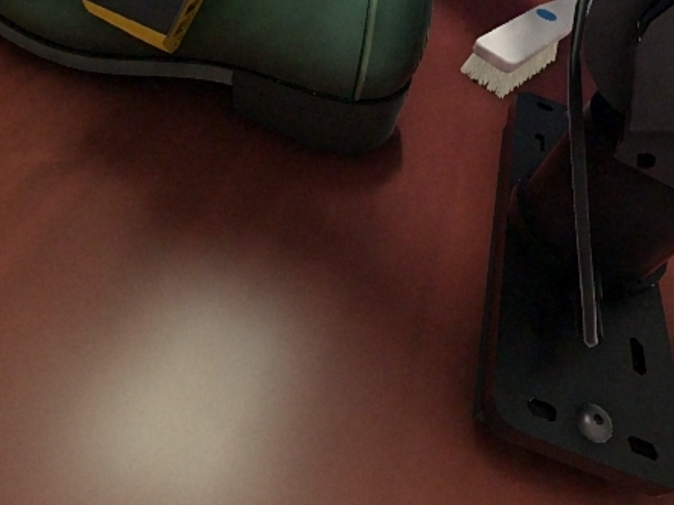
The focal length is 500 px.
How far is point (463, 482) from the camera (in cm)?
16.9
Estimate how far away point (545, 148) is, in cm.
26.2
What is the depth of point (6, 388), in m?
0.157
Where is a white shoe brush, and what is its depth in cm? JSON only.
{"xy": [505, 46], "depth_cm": 32.4}
